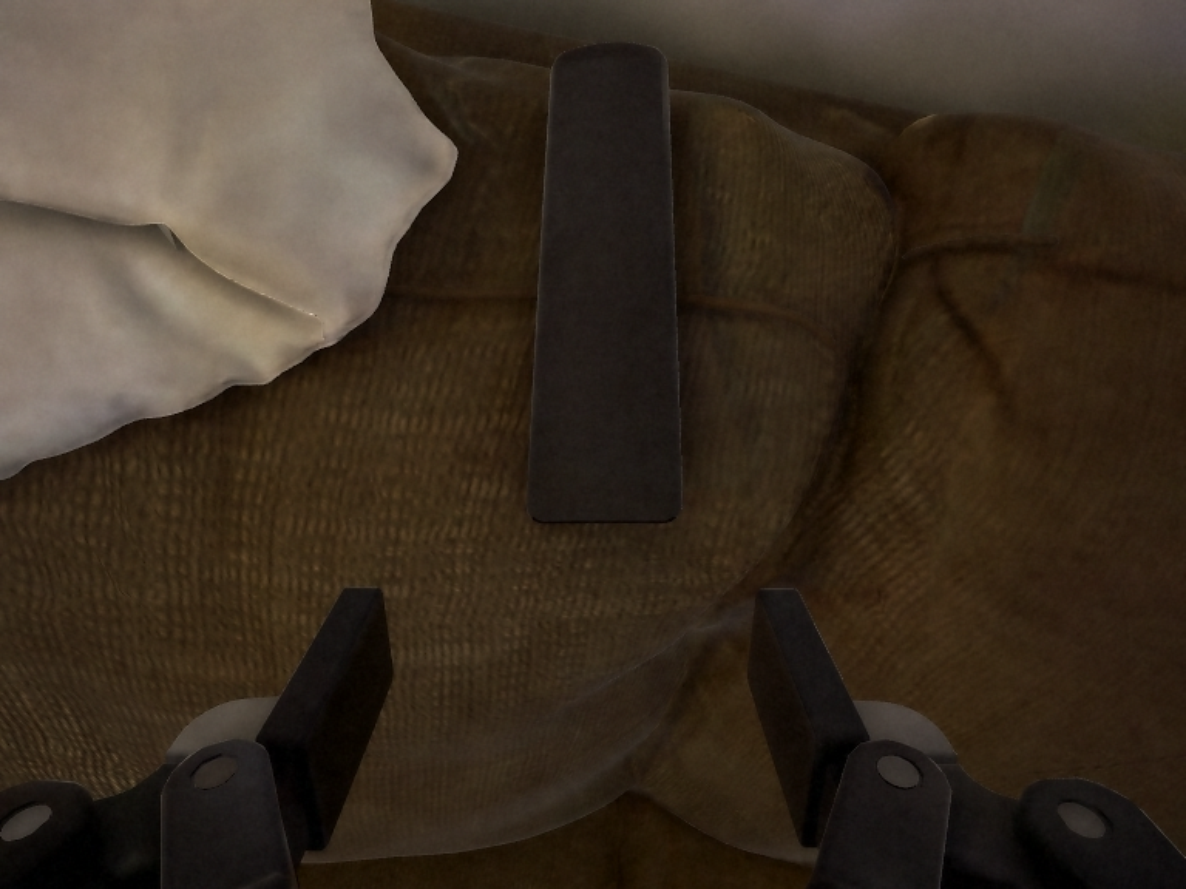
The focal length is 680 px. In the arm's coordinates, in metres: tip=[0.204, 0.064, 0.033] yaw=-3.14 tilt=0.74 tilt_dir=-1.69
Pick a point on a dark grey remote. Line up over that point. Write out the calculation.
Dark grey remote: at (584, 394)
Spot straight below the gripper: (543, 646)
Offset right in the picture ≈ 0.007 m
Offset up in the picture ≈ 0.068 m
Picture right, in the arm's axes = (cos(yaw), sin(yaw)) = (cos(-3.14), sin(-3.14)) = (-1.000, -0.002)
Picture up, in the arm's axes = (-sin(yaw), cos(yaw)) = (0.002, -1.000)
Move = offset right × picture right + offset up × picture up = 0.007 × (-1.000, -0.002) + 0.068 × (0.002, -1.000) = (-0.007, -0.068) m
New position = tip + move = (0.204, 0.064) + (-0.007, -0.068) = (0.197, -0.004) m
Length of the move = √((-0.007)² + (-0.068)²) = 0.068 m
Lined up already (within 0.02 m)? 0.068 ≥ 0.02, so no
